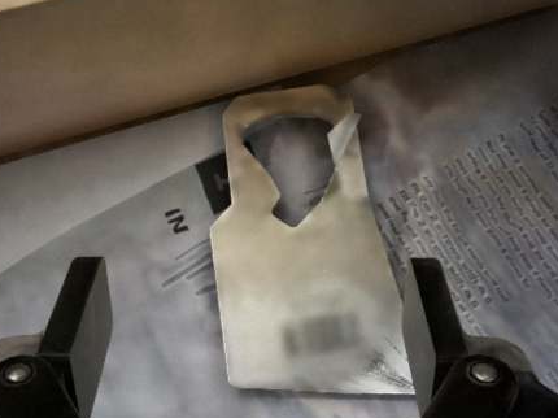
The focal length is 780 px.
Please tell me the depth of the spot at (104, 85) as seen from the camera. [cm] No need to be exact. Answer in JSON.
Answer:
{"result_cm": 24}
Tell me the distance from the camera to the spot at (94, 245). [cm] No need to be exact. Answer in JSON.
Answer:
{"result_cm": 26}
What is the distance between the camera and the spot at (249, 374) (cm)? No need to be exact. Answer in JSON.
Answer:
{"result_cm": 23}
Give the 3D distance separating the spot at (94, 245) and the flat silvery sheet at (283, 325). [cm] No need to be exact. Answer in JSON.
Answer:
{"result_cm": 7}
